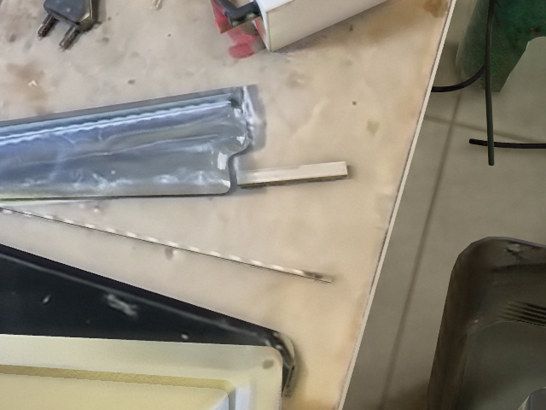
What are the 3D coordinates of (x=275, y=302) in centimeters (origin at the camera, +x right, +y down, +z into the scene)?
(0.2, 6.4, 138.2)

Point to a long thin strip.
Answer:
(130, 235)

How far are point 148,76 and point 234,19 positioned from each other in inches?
3.11

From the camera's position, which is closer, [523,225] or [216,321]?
[216,321]

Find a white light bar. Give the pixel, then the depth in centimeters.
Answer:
(270,175), 141.1 centimeters

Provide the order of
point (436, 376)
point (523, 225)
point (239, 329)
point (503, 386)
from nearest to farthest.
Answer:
point (239, 329)
point (503, 386)
point (436, 376)
point (523, 225)

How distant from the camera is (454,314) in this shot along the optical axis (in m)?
1.686

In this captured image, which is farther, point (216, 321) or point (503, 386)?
point (503, 386)

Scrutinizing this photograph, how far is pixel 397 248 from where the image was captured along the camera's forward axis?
2142mm

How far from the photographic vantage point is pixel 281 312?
137.9 cm

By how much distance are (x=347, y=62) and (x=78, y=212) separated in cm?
21.3

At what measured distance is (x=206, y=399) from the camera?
1.326 meters

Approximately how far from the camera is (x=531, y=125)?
7.184ft

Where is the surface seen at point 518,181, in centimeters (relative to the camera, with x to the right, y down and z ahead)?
(25.4, -2.4, 216.7)

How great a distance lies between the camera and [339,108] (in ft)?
4.702

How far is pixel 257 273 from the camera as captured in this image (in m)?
1.390

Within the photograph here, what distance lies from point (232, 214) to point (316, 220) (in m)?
0.056

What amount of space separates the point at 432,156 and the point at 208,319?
84.3 cm

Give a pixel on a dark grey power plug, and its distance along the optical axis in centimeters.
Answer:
[69,13], 145.2 centimeters

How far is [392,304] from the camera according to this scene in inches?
83.44
